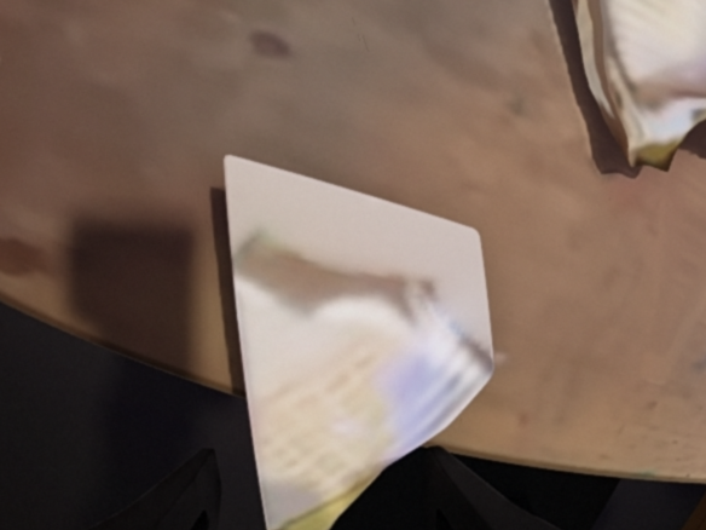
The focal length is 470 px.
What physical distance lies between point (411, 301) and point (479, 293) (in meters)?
0.01

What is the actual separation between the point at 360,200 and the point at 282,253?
0.02 meters

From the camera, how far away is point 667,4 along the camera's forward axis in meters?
0.08

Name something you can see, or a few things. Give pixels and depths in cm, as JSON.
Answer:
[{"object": "cream offcut", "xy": [328, 375], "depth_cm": 9.1}]

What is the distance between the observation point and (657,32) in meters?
0.09

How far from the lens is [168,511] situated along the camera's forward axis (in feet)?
0.22

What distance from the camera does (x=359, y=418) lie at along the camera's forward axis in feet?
0.31

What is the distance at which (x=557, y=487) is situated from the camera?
0.79m

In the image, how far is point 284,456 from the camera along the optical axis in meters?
0.10

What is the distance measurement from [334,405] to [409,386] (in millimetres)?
16

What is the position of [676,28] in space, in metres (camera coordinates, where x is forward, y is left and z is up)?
(0.082, -0.077, 0.053)

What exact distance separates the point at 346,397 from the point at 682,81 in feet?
0.35

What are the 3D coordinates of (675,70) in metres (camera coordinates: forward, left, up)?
(0.087, -0.078, 0.045)

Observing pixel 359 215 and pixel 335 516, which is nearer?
pixel 359 215

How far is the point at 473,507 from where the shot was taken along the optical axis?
0.227 ft

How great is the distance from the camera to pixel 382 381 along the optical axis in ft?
0.30
